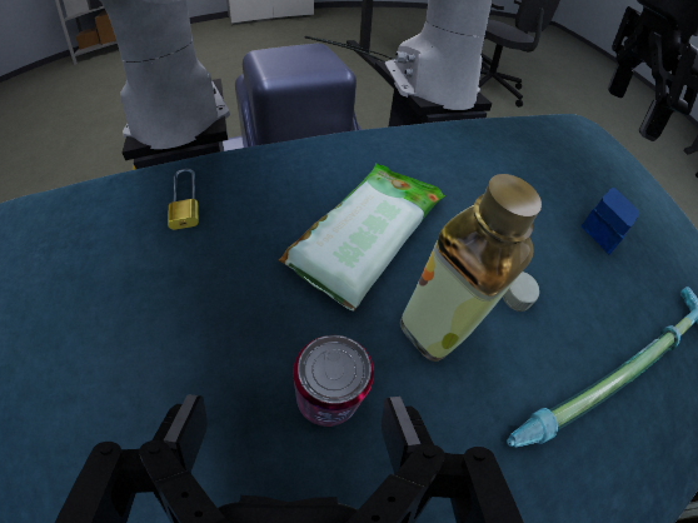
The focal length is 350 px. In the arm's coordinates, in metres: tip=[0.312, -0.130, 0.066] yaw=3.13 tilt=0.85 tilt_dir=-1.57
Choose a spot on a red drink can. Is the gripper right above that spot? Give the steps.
Red drink can: at (327, 385)
Where the gripper would land: (299, 436)
Error right in the image ≈ 0.020 m
Error up in the image ≈ 0.024 m
Image right, in the arm's axes = (cos(yaw), sin(yaw)) = (cos(3.13), sin(3.13)) = (-1.000, 0.012)
Image up, in the arm's axes = (-sin(yaw), cos(yaw)) = (-0.012, -1.000)
Move = error right · image right + error up · image up = 0.020 · (-1.000, 0.012) + 0.024 · (-0.012, -1.000) = (-0.020, -0.024) m
Goal = tip + move = (0.312, -0.130) + (-0.020, -0.024) = (0.292, -0.154) m
Length of the move = √((-0.020)² + (-0.024)²) = 0.031 m
Lined up (within 0.02 m)? 0.031 ≥ 0.02, so no
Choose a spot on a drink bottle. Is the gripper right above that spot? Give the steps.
Drink bottle: at (479, 234)
Where the gripper would land: (299, 436)
Error right in the image ≈ 0.112 m
Error up in the image ≈ 0.089 m
Image right, in the arm's axes = (cos(yaw), sin(yaw)) = (cos(3.13), sin(3.13)) = (-1.000, 0.012)
Image up, in the arm's axes = (-sin(yaw), cos(yaw)) = (-0.012, -1.000)
Move = error right · image right + error up · image up = 0.112 · (-1.000, 0.012) + 0.089 · (-0.012, -1.000) = (-0.113, -0.088) m
Goal = tip + move = (0.312, -0.130) + (-0.113, -0.088) = (0.199, -0.218) m
Length of the move = √((-0.113)² + (-0.088)²) = 0.143 m
Lined up (within 0.02 m)? 0.143 ≥ 0.02, so no
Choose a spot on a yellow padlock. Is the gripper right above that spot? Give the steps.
Yellow padlock: at (180, 215)
Where the gripper would land: (299, 436)
Error right in the image ≈ -0.142 m
Error up in the image ≈ 0.230 m
Image right, in the arm's axes = (cos(yaw), sin(yaw)) = (cos(3.13), sin(3.13)) = (-1.000, 0.012)
Image up, in the arm's axes = (-sin(yaw), cos(yaw)) = (-0.012, -1.000)
Move = error right · image right + error up · image up = -0.142 · (-1.000, 0.012) + 0.230 · (-0.012, -1.000) = (0.139, -0.232) m
Goal = tip + move = (0.312, -0.130) + (0.139, -0.232) = (0.451, -0.362) m
Length of the move = √(0.139² + (-0.232)²) = 0.270 m
Lined up (within 0.02 m)? 0.270 ≥ 0.02, so no
